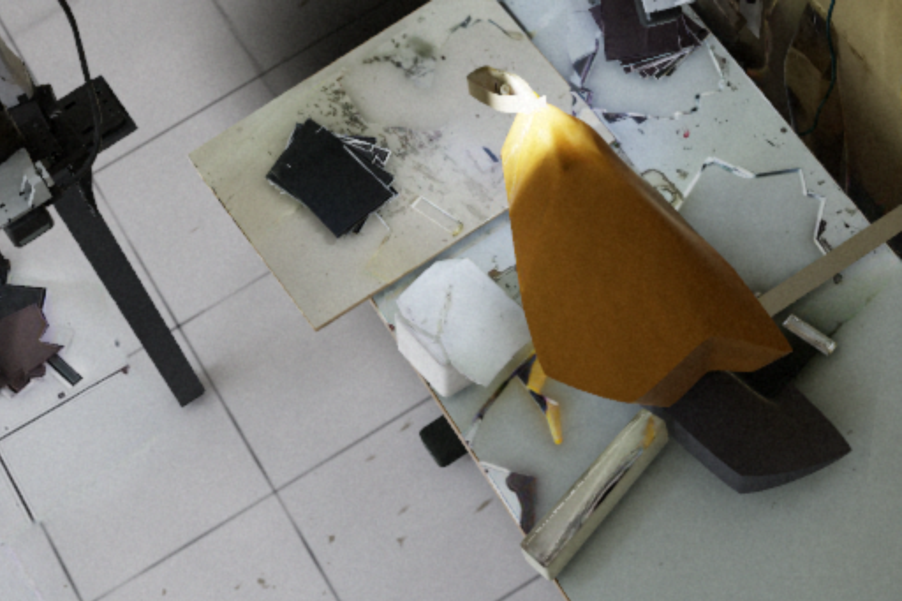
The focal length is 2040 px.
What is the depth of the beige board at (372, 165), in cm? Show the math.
Real size ≈ 38.3 cm
Edges: (250, 244), (545, 56)
Size in pixels = sqrt((545 - 250)^2 + (244 - 56)^2) = 350 px
Depth = focal length * real size / size in pixels = 2040 * 38.3 / 350 = 223.2 cm
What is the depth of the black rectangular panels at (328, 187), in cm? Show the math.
Real size ≈ 7.8 cm
Edges: (308, 208), (358, 158)
Size in pixels = sqrt((358 - 308)^2 + (208 - 158)^2) = 71 px
Depth = focal length * real size / size in pixels = 2040 * 7.8 / 71 = 224.1 cm
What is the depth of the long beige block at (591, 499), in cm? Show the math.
Real size ≈ 19.2 cm
Edges: (532, 565), (662, 421)
Size in pixels = sqrt((662 - 532)^2 + (565 - 421)^2) = 194 px
Depth = focal length * real size / size in pixels = 2040 * 19.2 / 194 = 201.9 cm
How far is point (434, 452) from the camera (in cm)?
280.4
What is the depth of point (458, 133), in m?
2.207
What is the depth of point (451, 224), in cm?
216.1
